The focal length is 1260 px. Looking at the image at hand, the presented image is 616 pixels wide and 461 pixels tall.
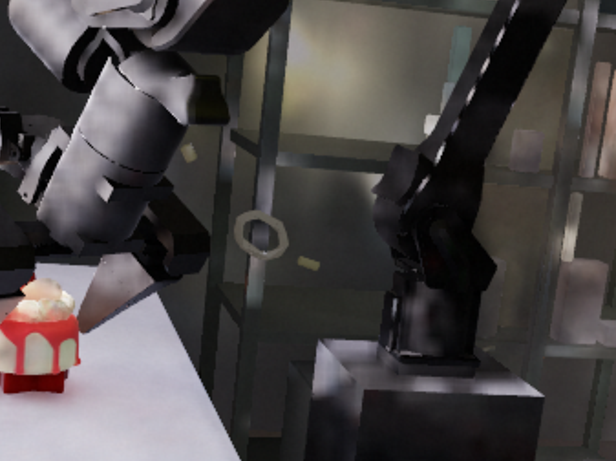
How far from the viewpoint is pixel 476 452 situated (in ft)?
3.019

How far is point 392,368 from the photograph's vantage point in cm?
95.4

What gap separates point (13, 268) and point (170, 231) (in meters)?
0.126

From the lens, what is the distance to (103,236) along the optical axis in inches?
29.01

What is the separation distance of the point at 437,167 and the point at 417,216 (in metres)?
0.038

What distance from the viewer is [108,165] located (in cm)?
71.2

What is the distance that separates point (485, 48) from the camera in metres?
0.936

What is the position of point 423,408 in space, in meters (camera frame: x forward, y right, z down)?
(0.904, 0.083, 0.129)

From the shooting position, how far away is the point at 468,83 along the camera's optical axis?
93.5 centimetres

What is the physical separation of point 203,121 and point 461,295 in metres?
0.324

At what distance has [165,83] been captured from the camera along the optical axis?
68.7 centimetres

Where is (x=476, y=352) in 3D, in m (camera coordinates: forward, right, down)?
(1.039, 0.139, 0.101)

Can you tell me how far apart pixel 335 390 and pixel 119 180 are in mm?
317

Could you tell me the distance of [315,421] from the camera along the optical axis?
1.015 metres

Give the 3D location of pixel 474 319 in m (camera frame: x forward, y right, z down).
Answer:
(0.958, 0.127, 0.068)

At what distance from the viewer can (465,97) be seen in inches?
36.58
